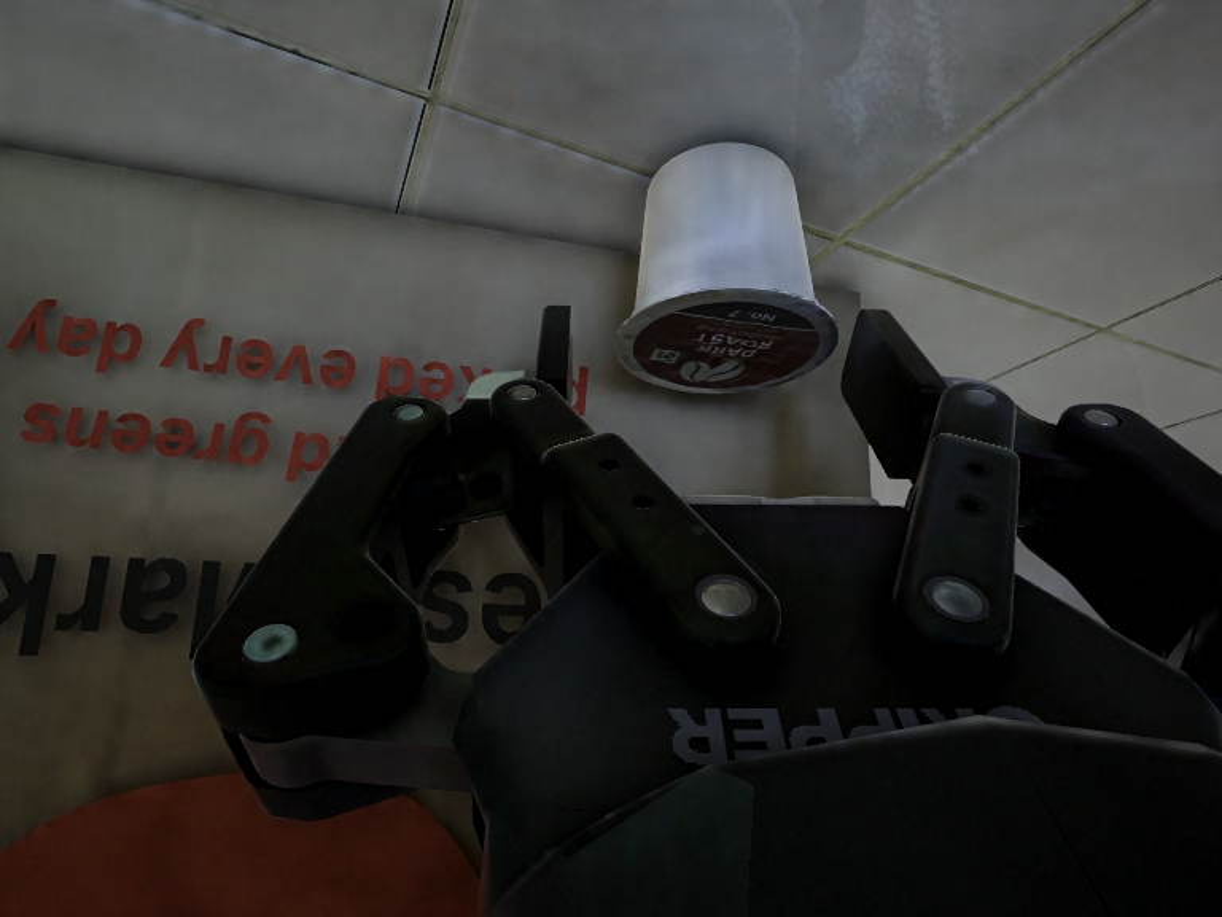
Does the small white cup surpass 8 cm in width? Write 1 for yes and 0 for no.
0
Can you tell how far the small white cup is from the camera, in cm? Just the number.
14.6
What is the maximum extent of the small white cup, in cm? Just the number.
5.8
